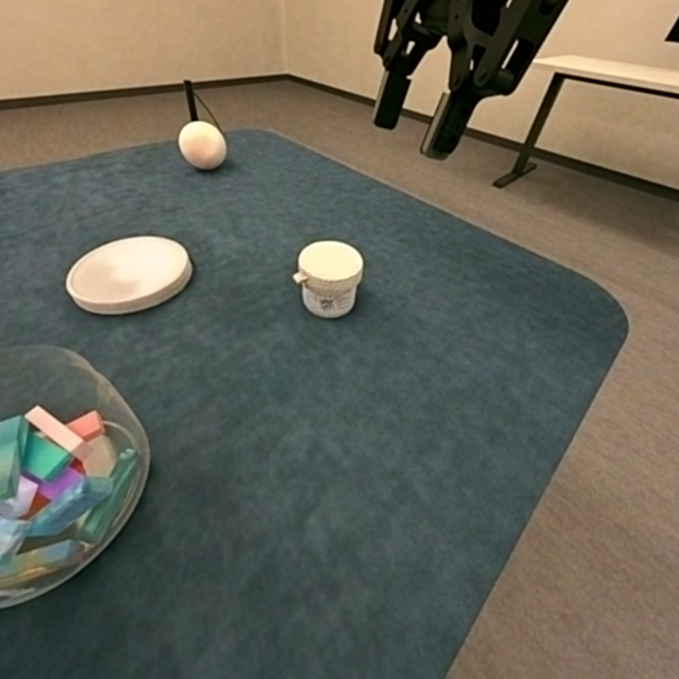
Prompt: Estimate, in the real 3D scene, the distance from the white ball at (206, 146) to the light peach block at (47, 428). Use a full sentence.
Response: The Euclidean distance from the white ball at (206, 146) to the light peach block at (47, 428) measures 40.3 cm.

Prompt: which one is more distant the muted teal block at (4, 454) or the white ball at (206, 146)
Use a full sentence.
Response: Of the muted teal block at (4, 454) and the white ball at (206, 146), the more distant from the viewpoint is the white ball.

Prompt: What depth would a depth sensor at the camera report for the light peach block at (47, 428)? Use a full sentence.
Response: Measured from the camera, the light peach block at (47, 428) is 19.1 cm away.

